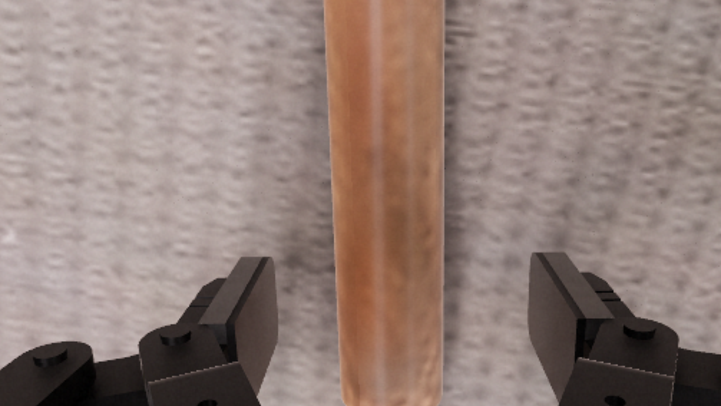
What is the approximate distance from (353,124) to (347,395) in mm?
67

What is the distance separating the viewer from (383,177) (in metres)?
0.139

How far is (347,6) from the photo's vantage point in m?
0.132

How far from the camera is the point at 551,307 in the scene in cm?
13.2

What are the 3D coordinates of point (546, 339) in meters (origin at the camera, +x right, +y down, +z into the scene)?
(0.039, 0.028, 0.136)

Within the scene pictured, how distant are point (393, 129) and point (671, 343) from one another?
0.066m

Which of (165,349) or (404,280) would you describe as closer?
(165,349)

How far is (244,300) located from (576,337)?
6.1 centimetres

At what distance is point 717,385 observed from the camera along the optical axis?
0.325ft

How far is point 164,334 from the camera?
0.354ft

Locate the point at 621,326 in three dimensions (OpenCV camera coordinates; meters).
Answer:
(0.043, 0.020, 0.108)

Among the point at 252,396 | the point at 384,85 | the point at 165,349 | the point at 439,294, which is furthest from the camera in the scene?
the point at 439,294

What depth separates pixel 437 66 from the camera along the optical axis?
0.455 feet

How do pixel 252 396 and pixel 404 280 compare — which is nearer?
pixel 252 396

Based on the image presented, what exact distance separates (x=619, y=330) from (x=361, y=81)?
69 millimetres

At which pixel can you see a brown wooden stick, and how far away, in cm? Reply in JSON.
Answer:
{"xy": [380, 267], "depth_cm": 14.5}

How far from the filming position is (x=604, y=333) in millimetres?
106

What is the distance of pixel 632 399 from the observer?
3.11 inches
